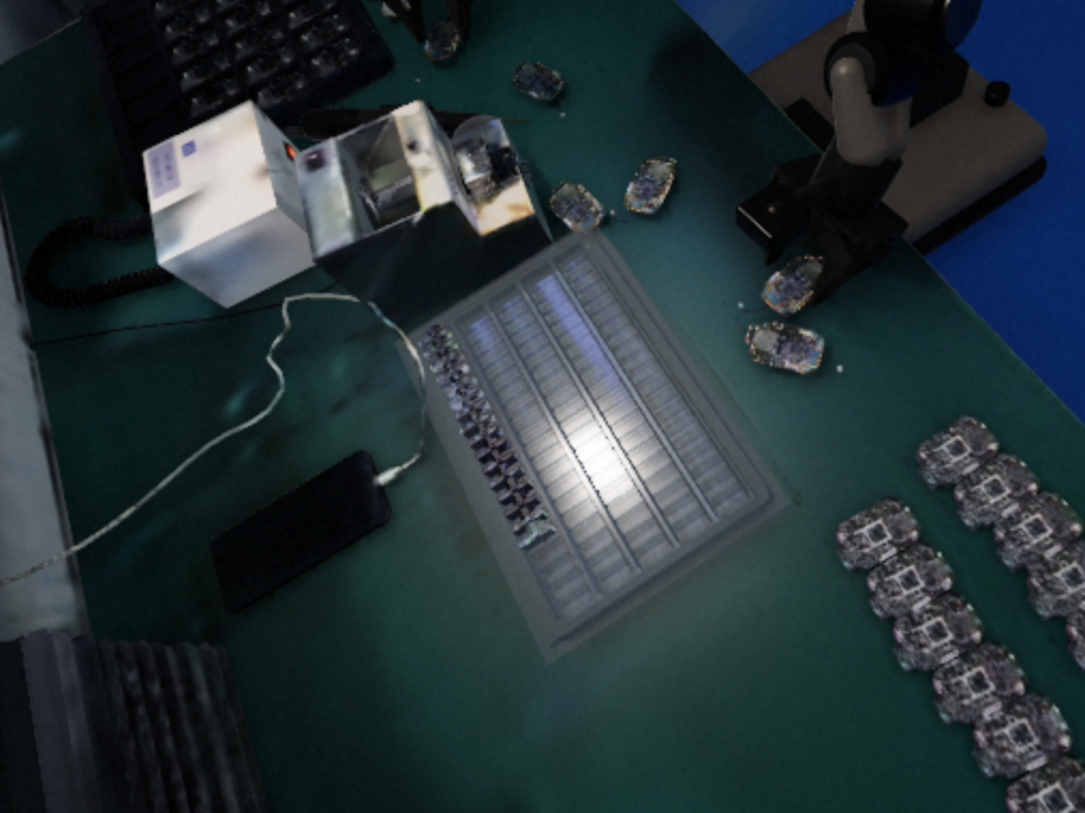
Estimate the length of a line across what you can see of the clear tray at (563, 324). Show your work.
Real size ≈ 30.7 cm
Opposite edges: (475, 292), (669, 583)
Size in pixels = √((669 − 475)² + (583 − 292)²) = 350 px
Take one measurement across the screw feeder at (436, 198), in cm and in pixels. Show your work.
Real size ≈ 21.3 cm
Opposite edges: (312, 253), (525, 160)
Size in pixels = √((525 − 312)² + (253 − 160)²) = 232 px
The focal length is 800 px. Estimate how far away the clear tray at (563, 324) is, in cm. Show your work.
Depth = focal length × real size / size in pixels = 800 × 30.7 / 350 = 70.2 cm
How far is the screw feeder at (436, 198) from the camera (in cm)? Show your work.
Depth = focal length × real size / size in pixels = 800 × 21.3 / 232 = 73.4 cm
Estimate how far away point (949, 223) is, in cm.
143.0
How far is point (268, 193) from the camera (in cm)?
77.4
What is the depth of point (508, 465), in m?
0.651
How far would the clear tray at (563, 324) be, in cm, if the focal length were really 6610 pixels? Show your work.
Depth = focal length × real size / size in pixels = 6610 × 30.7 / 350 = 579.8 cm
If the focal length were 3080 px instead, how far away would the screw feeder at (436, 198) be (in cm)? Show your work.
Depth = focal length × real size / size in pixels = 3080 × 21.3 / 232 = 282.8 cm
